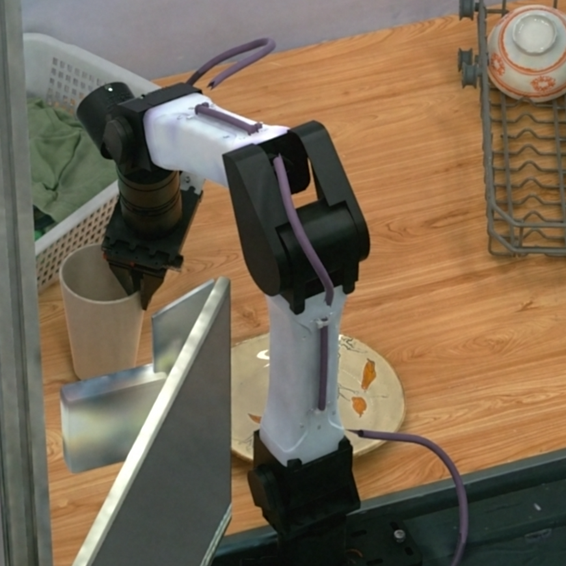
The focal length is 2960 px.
Question: i need the depth for the grey dish rack at (482, 62)
Answer: 3.20 m.

Question: i need the depth for the spot at (445, 54)
Answer: 3.37 m.

Question: i need the depth for the spot at (363, 209)
Answer: 3.16 m.

Question: i need the depth for the spot at (552, 58)
Answer: 3.26 m.

Question: i need the depth for the spot at (438, 550)
Answer: 2.77 m.

Question: i need the depth for the spot at (542, 172)
Answer: 3.21 m.

Question: depth of the spot at (302, 86)
Answer: About 3.32 m from the camera.

Question: Find the depth of the spot at (350, 156).
Answer: Somewhere near 3.23 m.

